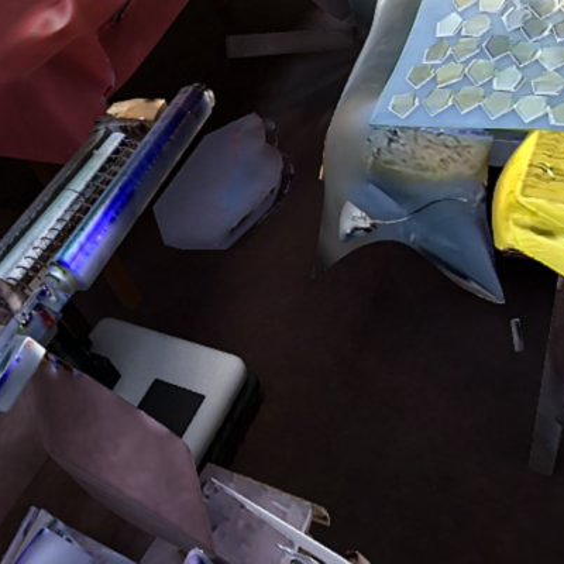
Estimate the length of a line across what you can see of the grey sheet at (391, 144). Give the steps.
Actual size ≈ 25.7 cm
Opposite edges: (327, 137), (489, 155)
Apparent size = sqrt((489 - 327)^2 + (155 - 137)^2) = 163 px
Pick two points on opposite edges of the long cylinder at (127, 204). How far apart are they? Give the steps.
Actual size ≈ 3.7 cm
Opposite edges: (107, 189), (140, 214)
Apparent size = sqrt((140 - 107)^2 + (214 - 189)^2) = 41 px
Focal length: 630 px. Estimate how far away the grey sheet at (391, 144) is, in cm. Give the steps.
Depth = focal length * actual size / apparent size = 630 * 25.7 / 163 = 99.3 cm
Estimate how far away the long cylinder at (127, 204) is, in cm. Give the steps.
Depth = focal length * actual size / apparent size = 630 * 3.7 / 41 = 56.9 cm
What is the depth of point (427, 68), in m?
0.972
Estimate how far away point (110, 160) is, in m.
0.734
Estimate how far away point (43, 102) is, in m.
1.187
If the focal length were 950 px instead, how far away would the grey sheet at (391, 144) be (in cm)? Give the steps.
Depth = focal length * actual size / apparent size = 950 * 25.7 / 163 = 149.8 cm
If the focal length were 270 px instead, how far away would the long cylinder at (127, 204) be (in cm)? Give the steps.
Depth = focal length * actual size / apparent size = 270 * 3.7 / 41 = 24.4 cm
